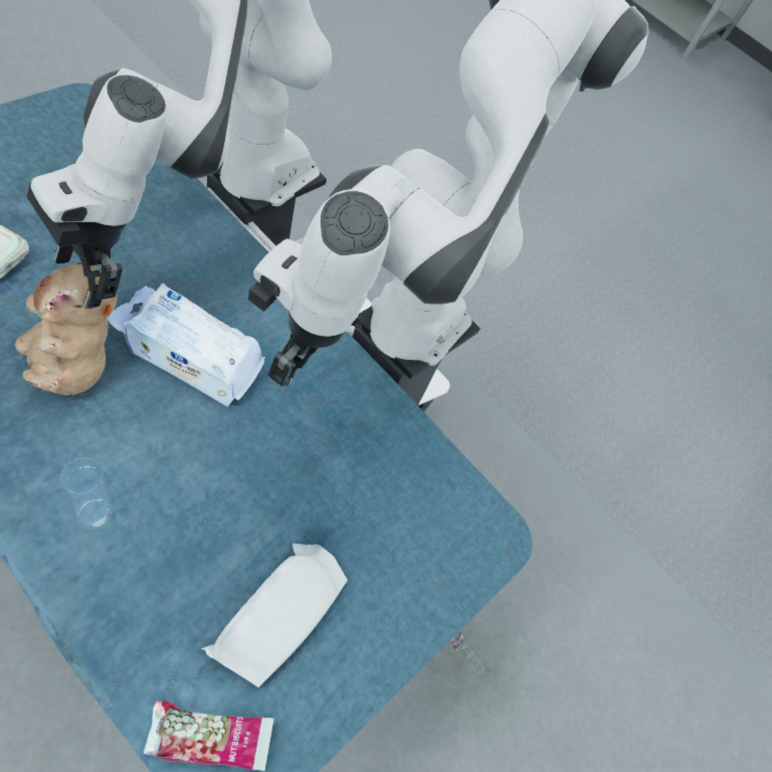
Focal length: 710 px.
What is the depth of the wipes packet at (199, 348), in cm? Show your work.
Real size ≈ 26.9 cm
Edge pixels: (124, 303), (252, 381)
Apparent size = √((252 - 124)² + (381 - 303)²) = 150 px
Distance from the camera = focal length · real size / apparent size = 710 · 26.9 / 150 = 127.3 cm
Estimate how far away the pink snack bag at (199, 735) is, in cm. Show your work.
Real size ≈ 15.8 cm
Edge pixels: (150, 728), (268, 747)
Apparent size = √((268 - 150)² + (747 - 728)²) = 120 px
Distance from the camera = focal length · real size / apparent size = 710 · 15.8 / 120 = 93.5 cm
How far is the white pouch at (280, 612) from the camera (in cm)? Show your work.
Real size ≈ 23.2 cm
Edge pixels: (231, 669), (331, 554)
Apparent size = √((331 - 231)² + (669 - 554)²) = 152 px
Distance from the camera = focal length · real size / apparent size = 710 · 23.2 / 152 = 108.4 cm
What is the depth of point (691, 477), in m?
2.34
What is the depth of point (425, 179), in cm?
111.4
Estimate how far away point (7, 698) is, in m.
1.59
